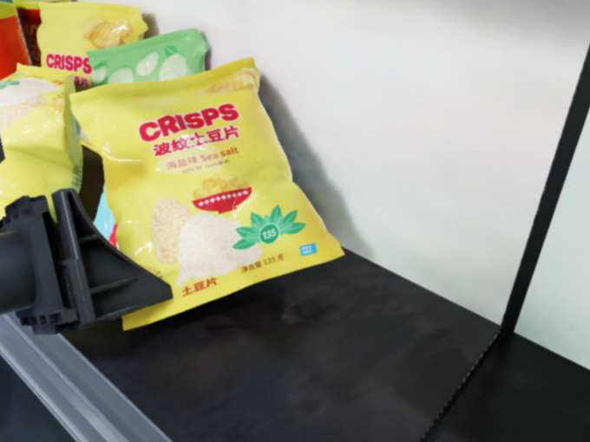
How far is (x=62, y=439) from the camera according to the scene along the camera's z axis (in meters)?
0.852

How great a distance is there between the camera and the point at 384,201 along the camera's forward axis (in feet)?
1.625

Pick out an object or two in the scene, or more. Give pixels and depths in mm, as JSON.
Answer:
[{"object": "large yellow chip bag", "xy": [186, 164], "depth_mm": 443}]

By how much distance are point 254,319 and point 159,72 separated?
0.301 meters

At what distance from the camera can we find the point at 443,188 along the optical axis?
44.3 centimetres

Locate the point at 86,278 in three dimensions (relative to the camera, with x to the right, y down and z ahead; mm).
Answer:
(-147, 41, 370)

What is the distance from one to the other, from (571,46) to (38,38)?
0.629 m

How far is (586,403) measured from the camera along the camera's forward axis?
390mm

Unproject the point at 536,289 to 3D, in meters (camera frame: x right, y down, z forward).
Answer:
(0.207, 0.058, 0.420)

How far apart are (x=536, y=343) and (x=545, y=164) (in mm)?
171

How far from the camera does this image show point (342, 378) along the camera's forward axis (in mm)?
413

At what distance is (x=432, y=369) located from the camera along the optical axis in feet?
1.376

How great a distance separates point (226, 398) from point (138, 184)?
0.192 metres

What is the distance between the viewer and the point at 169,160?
44.1 cm

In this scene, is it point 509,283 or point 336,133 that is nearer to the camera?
point 509,283

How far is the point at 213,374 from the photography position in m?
0.418

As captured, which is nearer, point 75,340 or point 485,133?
point 485,133

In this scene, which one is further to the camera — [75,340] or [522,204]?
[75,340]
